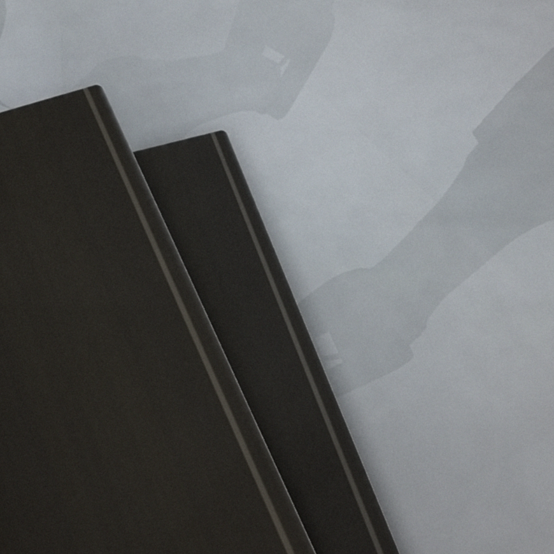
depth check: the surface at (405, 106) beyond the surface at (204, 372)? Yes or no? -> Yes.
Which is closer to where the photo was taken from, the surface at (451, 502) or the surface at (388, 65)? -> The surface at (451, 502).
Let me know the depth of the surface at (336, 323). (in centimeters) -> About 21.4 centimeters.
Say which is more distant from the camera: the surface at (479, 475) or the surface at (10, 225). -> The surface at (479, 475).
